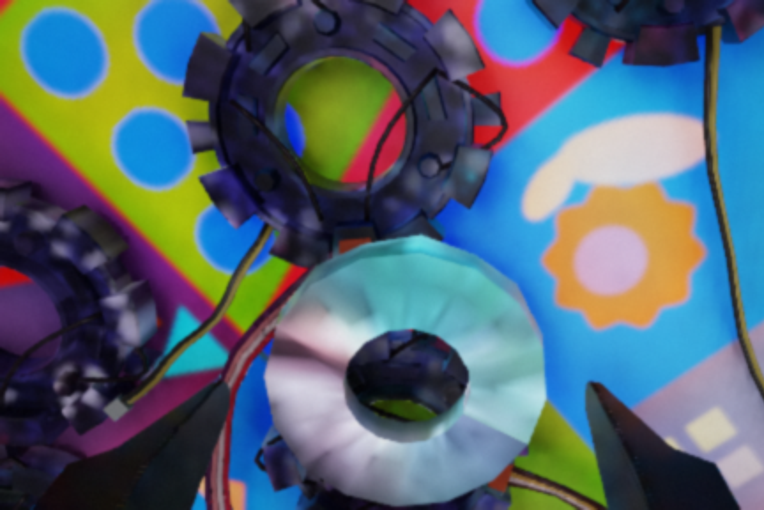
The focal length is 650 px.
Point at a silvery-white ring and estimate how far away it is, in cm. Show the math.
Pixel: (322, 321)
Endpoints: (265, 384), (544, 358)
Size in the image = √((544 - 265)² + (384 - 358)²) = 280 px
Real size ≈ 5.9 cm
Distance = focal length × real size / size in the image = 650 × 5.9 / 280 = 13.7 cm
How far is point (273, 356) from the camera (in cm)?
13.4
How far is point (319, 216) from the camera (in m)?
0.140
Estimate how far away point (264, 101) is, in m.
0.135
